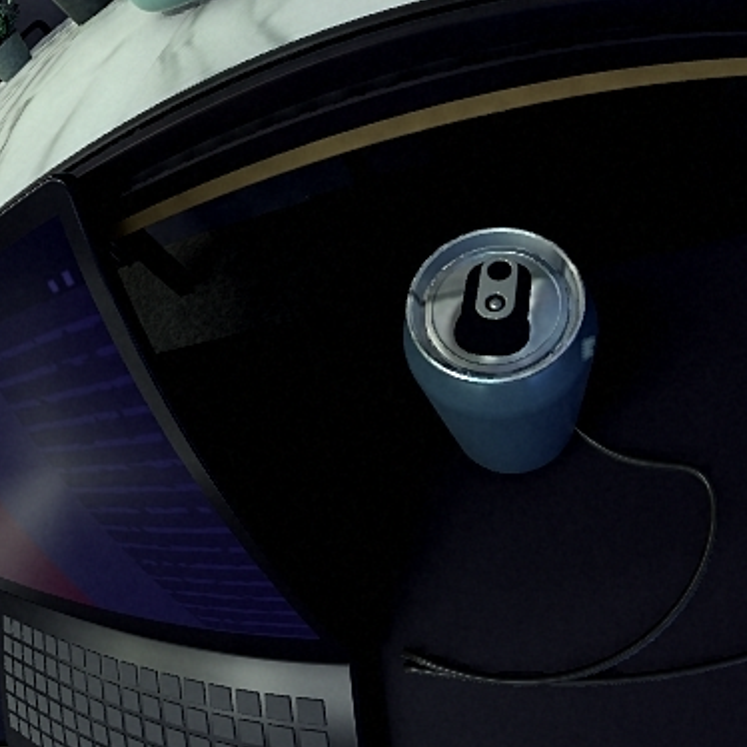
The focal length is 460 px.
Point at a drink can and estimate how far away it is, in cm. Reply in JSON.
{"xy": [514, 412], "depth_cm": 13.1}
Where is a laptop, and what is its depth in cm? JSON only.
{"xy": [120, 664], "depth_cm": 19.6}
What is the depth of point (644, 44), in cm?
8.1
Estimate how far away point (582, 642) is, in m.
0.169
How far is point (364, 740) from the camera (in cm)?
15.6
